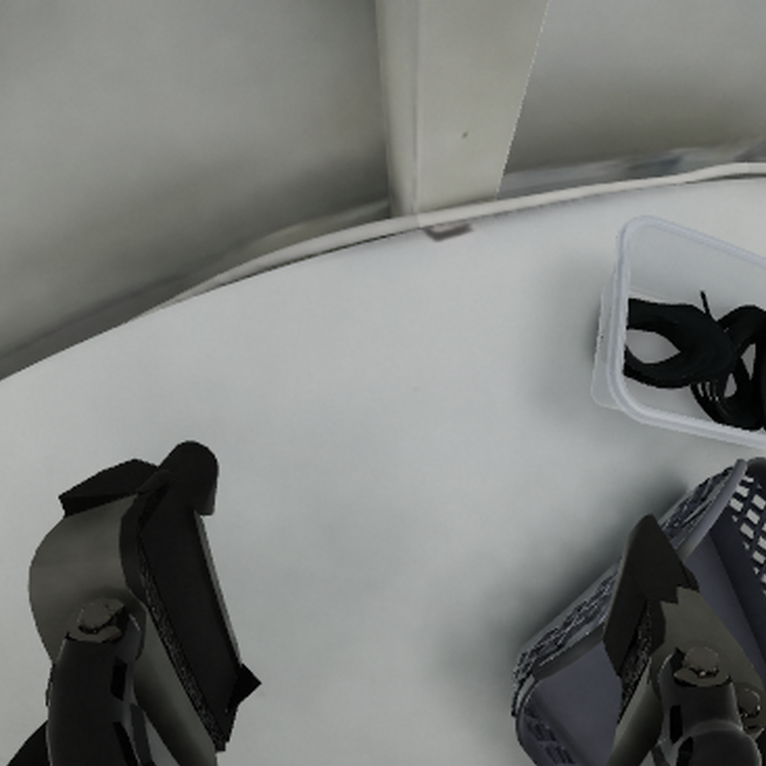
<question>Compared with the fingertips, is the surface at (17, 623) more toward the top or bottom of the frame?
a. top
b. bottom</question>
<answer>b. bottom</answer>
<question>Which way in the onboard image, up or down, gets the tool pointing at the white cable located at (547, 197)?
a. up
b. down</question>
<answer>a. up</answer>
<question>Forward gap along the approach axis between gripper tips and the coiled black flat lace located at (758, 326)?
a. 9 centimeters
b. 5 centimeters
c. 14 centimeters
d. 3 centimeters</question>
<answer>c. 14 centimeters</answer>
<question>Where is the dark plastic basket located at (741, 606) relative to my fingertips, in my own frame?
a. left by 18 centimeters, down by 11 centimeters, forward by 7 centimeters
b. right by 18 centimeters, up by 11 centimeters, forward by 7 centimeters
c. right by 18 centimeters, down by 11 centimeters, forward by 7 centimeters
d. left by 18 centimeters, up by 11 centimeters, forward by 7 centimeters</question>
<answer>c. right by 18 centimeters, down by 11 centimeters, forward by 7 centimeters</answer>
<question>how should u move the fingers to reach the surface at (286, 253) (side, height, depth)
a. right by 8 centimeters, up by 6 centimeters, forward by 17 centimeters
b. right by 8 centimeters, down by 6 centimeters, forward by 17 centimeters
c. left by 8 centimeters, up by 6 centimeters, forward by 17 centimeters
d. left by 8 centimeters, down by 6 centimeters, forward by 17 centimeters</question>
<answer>c. left by 8 centimeters, up by 6 centimeters, forward by 17 centimeters</answer>
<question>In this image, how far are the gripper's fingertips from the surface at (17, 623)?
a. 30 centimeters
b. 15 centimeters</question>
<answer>a. 30 centimeters</answer>
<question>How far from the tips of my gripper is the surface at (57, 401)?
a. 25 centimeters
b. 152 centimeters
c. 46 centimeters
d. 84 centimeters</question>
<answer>a. 25 centimeters</answer>
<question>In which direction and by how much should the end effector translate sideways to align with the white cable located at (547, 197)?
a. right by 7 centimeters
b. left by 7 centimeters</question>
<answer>a. right by 7 centimeters</answer>
